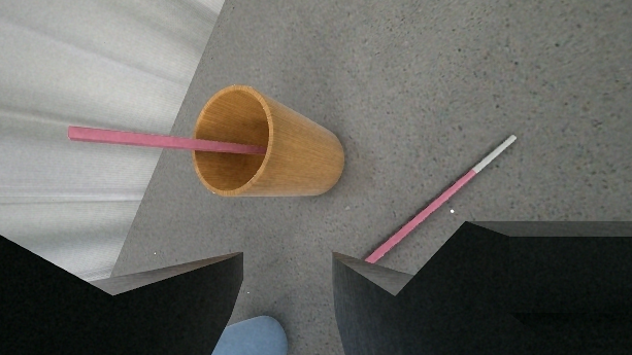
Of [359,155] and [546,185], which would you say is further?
[359,155]

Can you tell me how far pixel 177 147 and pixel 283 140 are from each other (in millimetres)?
81

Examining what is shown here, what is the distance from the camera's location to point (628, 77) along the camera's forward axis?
0.191m

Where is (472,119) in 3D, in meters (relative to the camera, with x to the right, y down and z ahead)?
(0.137, -0.051, 0.235)

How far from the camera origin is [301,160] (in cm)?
20.9

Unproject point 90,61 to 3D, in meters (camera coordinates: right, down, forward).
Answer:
(-0.294, -0.152, 0.344)

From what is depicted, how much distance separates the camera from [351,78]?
0.960 feet

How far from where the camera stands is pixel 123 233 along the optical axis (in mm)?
528

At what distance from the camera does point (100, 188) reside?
1.453 feet

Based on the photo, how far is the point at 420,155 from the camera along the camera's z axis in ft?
0.831

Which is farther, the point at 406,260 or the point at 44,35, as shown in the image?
the point at 44,35

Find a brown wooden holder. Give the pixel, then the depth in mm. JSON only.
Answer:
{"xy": [321, 161], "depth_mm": 238}

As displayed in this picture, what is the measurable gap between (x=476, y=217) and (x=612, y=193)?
0.085 meters

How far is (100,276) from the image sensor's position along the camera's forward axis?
1.674ft

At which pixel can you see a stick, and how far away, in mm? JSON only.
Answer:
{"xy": [456, 185], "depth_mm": 232}

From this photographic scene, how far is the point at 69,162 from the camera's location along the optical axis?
0.397 meters

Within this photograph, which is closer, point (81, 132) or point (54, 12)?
point (81, 132)

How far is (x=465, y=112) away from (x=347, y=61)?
13.4cm

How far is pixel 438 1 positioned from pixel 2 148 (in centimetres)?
53.9
